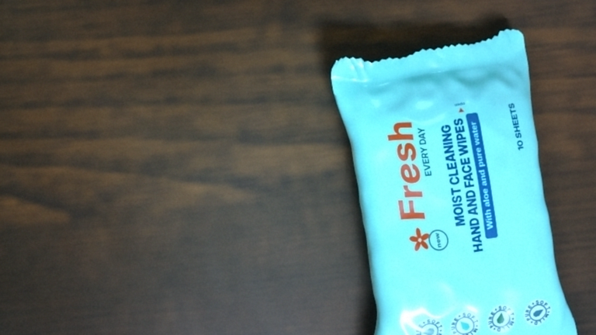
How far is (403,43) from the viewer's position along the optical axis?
28.3 cm

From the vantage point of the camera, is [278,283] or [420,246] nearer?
[420,246]

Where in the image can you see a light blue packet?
[464,136]

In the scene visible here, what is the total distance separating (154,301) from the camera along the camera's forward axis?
0.897 feet

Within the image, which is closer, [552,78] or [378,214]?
[378,214]

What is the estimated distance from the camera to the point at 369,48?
28.2 cm

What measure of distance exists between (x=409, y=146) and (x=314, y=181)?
0.045 meters

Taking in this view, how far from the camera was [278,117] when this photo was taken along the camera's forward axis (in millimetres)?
280

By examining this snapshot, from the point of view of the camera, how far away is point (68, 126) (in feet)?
0.915

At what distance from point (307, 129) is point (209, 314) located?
8.3 cm

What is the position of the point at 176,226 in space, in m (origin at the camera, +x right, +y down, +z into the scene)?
(-0.048, 0.024, 0.276)

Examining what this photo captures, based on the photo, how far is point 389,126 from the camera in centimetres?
25.2

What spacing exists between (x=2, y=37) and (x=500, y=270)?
21.5cm

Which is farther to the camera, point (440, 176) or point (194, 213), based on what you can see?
point (194, 213)

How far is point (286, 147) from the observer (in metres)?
0.279

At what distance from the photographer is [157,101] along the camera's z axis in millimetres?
280

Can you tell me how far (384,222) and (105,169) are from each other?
0.113m

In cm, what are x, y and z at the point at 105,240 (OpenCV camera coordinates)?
(-7.6, 2.9, 27.5)
